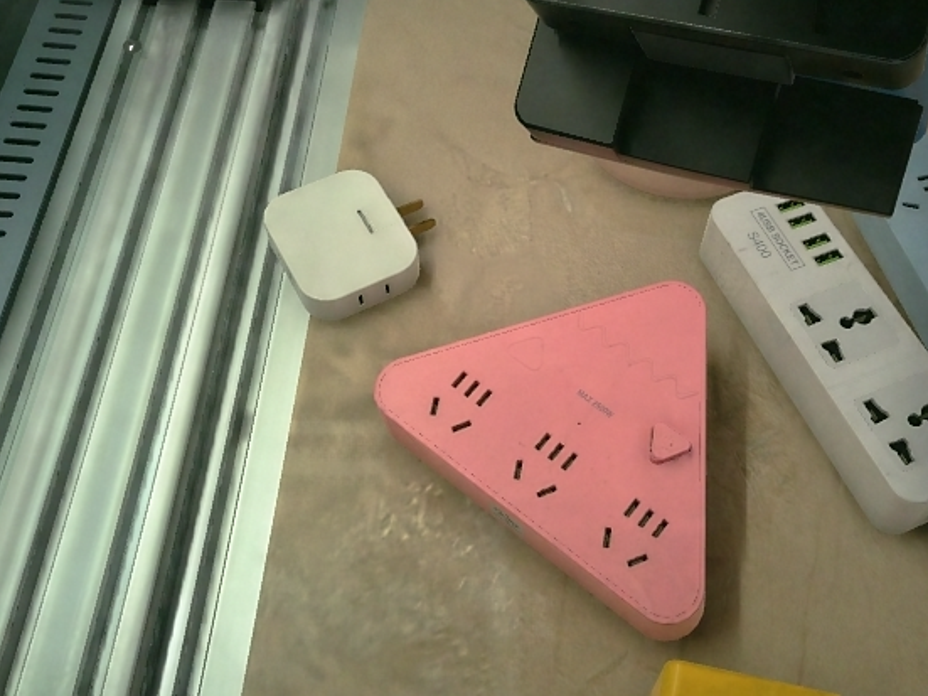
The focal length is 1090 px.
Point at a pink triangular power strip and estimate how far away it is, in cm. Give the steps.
Pixel: (592, 422)
Edges: (418, 458), (705, 460)
Apparent size = sqrt((705 - 418)**2 + (460 - 458)**2) = 287 px
Real size ~ 11.3 cm
Distance from the camera = focal length * real size / apparent size = 1090 * 11.3 / 287 = 42.9 cm
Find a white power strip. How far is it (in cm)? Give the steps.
Pixel: (832, 356)
Edges: (792, 400), (907, 324)
Apparent size = sqrt((907 - 792)**2 + (400 - 324)**2) = 138 px
Real size ~ 5.7 cm
Distance from the camera = focal length * real size / apparent size = 1090 * 5.7 / 138 = 45.0 cm
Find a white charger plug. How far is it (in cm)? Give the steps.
Pixel: (341, 258)
Edges: (283, 269), (402, 217)
Apparent size = sqrt((402 - 283)**2 + (269 - 217)**2) = 130 px
Real size ~ 5.7 cm
Distance from the camera = focal length * real size / apparent size = 1090 * 5.7 / 130 = 47.8 cm
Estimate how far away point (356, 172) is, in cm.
50.4
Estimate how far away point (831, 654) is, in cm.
41.0
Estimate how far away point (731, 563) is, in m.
0.43
